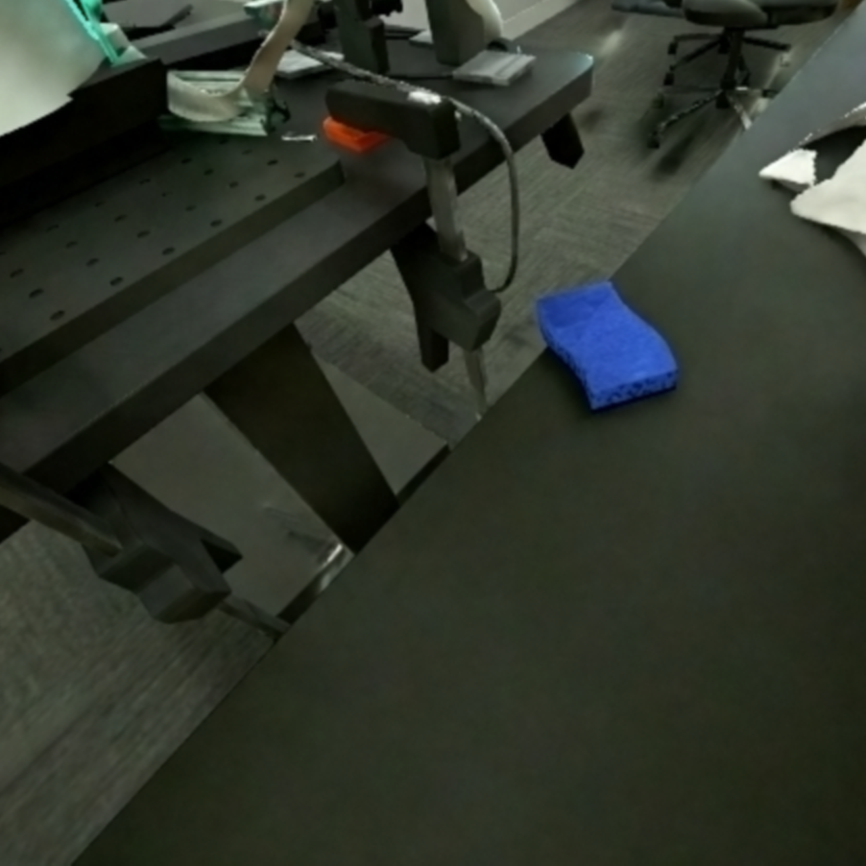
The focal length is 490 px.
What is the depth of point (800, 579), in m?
0.271
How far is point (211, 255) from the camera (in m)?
0.240
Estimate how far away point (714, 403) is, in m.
0.345
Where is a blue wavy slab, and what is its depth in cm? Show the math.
Location: (620, 355)
Edges: (569, 369), (642, 321)
Apparent size = sqrt((642 - 569)^2 + (369 - 321)^2) = 87 px
Actual size: about 6.6 cm
Distance from the camera = focal length * actual size / apparent size = 490 * 6.6 / 87 = 37.2 cm
